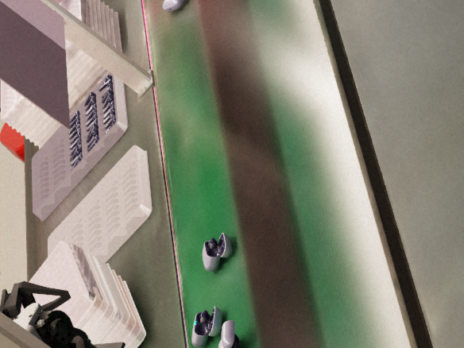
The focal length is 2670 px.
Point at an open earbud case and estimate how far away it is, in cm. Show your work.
Position in the image: (223, 249)
Endpoints: (203, 260), (231, 244)
Span in pixels = sqrt((231 - 203)^2 + (260 - 244)^2) = 32 px
True span ≈ 5.1 cm
Distance from the camera = focal length * true span / span in pixels = 2670 * 5.1 / 32 = 425.5 cm
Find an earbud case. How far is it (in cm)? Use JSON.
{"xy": [214, 322], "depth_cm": 408.6}
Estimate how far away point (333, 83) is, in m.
4.32
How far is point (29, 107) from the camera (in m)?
5.34
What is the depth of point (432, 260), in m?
3.64
